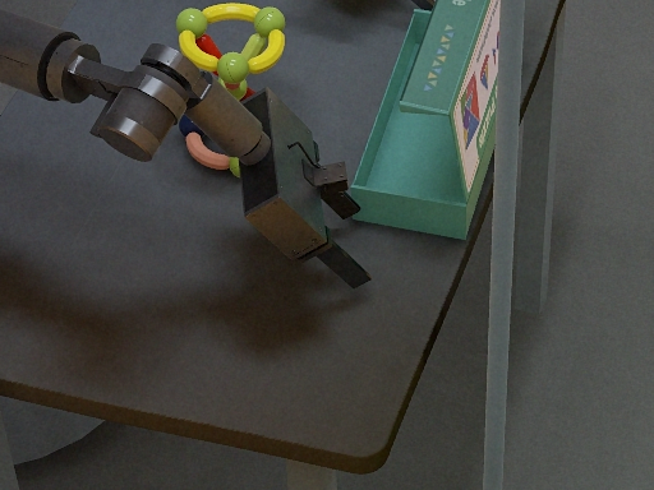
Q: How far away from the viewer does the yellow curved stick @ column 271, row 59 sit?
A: Roughly 7.1 feet
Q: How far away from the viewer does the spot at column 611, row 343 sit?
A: Roughly 10.0 feet
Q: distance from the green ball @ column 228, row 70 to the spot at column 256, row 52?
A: Roughly 0.3 feet
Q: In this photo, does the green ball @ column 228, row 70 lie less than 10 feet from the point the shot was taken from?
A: Yes
